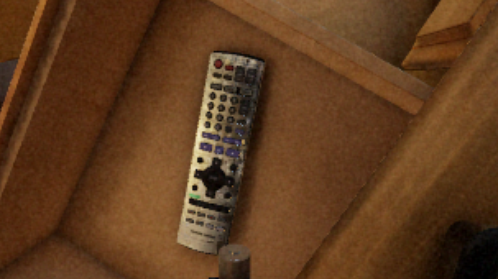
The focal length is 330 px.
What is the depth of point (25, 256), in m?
0.343
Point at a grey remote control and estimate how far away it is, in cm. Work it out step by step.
Pixel: (216, 197)
Opposite edges: (198, 250), (239, 52)
Apparent span = √((239 - 198)² + (250 - 52)²) = 202 px
Real span ≈ 19.3 cm
Depth = focal length × real span / apparent span = 330 × 19.3 / 202 = 31.5 cm
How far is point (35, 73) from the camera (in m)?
0.229
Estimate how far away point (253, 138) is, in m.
0.325
